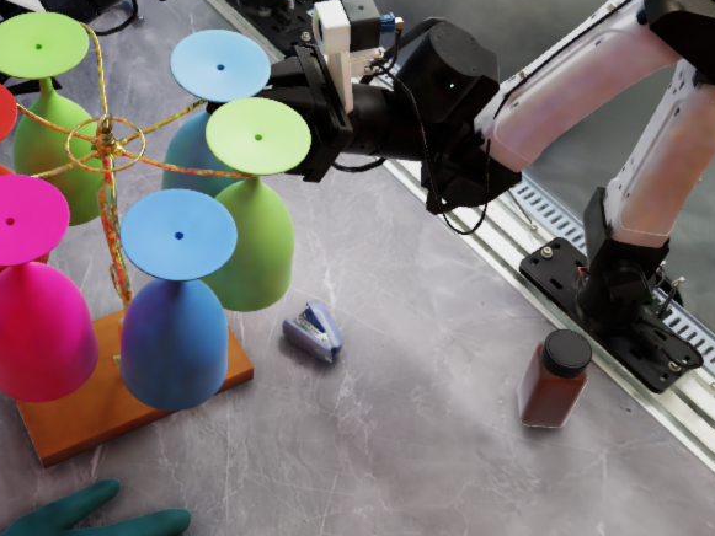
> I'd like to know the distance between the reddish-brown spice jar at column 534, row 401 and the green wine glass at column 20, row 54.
546 millimeters
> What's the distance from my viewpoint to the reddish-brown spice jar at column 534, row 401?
945 millimeters
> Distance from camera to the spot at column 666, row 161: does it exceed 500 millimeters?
Yes
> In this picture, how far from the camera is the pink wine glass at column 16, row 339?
686 millimeters
